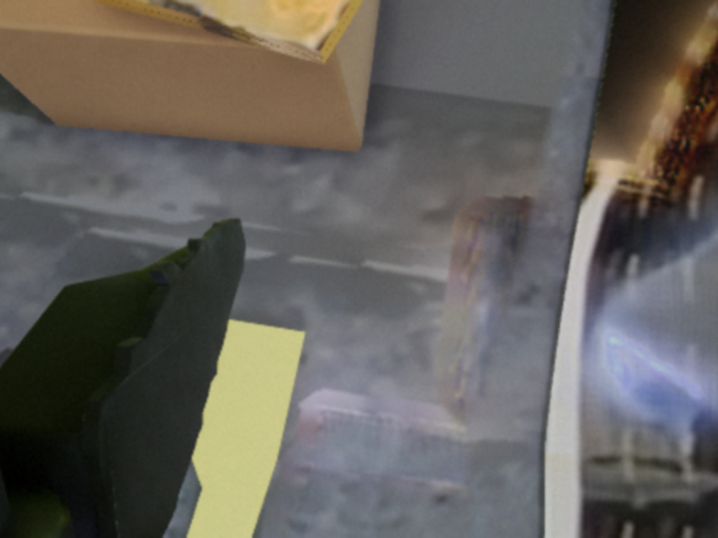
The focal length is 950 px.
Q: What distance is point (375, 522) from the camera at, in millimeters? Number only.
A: 308
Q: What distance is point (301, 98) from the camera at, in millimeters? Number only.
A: 290
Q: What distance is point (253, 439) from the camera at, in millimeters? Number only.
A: 314
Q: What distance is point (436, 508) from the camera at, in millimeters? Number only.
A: 307
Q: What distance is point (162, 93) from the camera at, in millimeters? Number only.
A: 300
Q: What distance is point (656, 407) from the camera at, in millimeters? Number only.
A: 305
